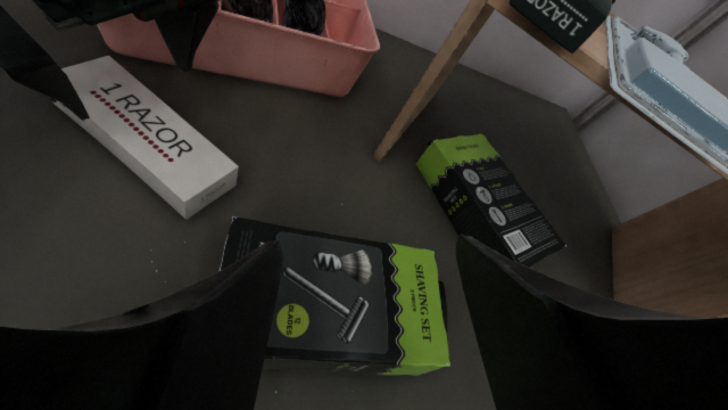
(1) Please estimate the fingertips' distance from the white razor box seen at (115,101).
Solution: 276 mm in a straight line.
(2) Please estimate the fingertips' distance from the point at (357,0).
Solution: 447 mm in a straight line.
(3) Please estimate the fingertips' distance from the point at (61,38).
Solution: 415 mm in a straight line.
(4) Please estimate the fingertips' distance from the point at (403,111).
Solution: 240 mm in a straight line.
